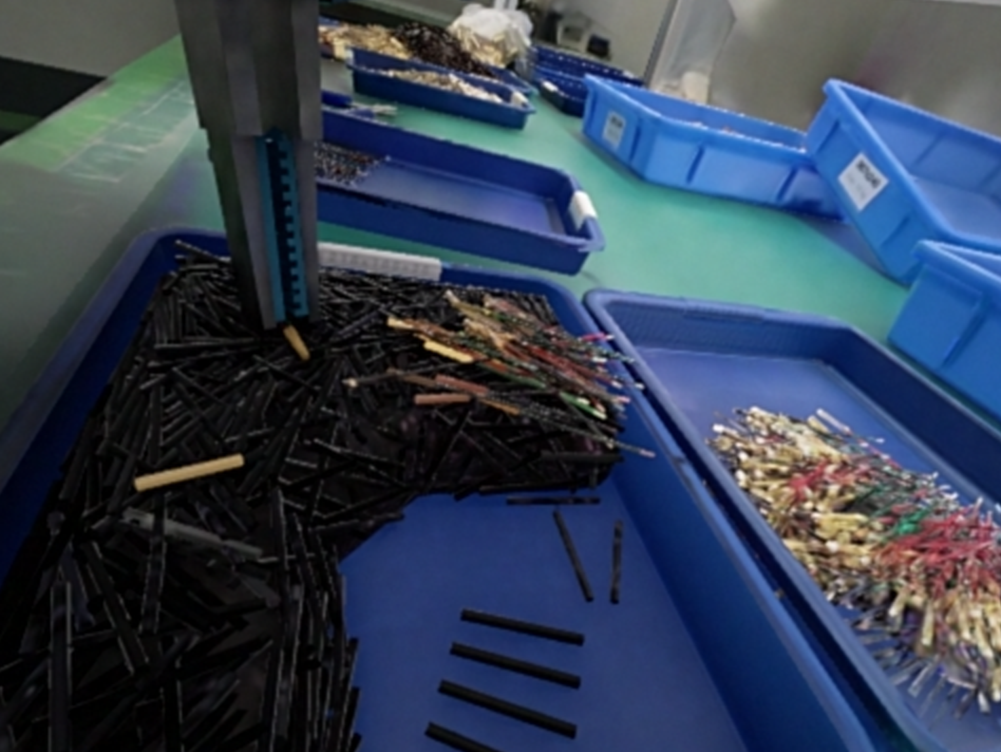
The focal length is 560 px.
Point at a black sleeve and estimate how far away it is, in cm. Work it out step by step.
Location: (543, 674)
Opposite edges: (449, 647), (580, 683)
Span in pixels = √((580 - 449)² + (683 - 647)²) = 136 px
True span ≈ 3.0 cm
Distance = focal length · true span / span in pixels = 560 · 3.0 / 136 = 12.4 cm
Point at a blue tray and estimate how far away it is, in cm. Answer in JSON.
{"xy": [421, 208], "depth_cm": 29.6}
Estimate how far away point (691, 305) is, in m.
0.28
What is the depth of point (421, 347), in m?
0.18
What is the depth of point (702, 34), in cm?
105.3
